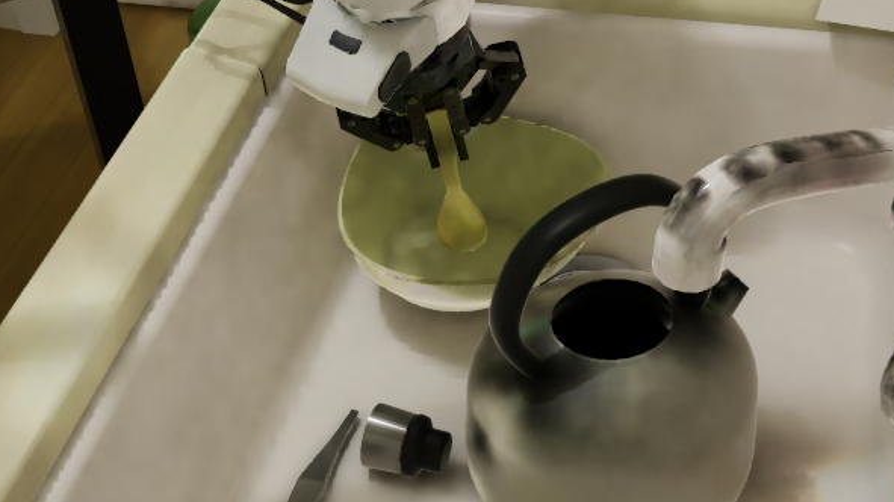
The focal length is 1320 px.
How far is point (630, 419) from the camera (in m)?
0.750
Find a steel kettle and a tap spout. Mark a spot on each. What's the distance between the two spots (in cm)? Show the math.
Steel kettle: at (571, 443), depth ~ 75.7 cm
Tap spout: at (813, 164), depth ~ 48.5 cm
Offset across the image ~ 13.6 cm
Depth offset = 75.7 - 48.5 = 27.2 cm
Distance = sqrt(offset across the image**2 + depth offset**2) = sqrt(13.6**2 + 27.2**2) = 30.4 cm
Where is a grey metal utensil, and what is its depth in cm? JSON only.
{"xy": [316, 481], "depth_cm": 87.8}
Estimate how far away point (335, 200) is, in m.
1.028
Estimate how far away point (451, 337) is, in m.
0.973
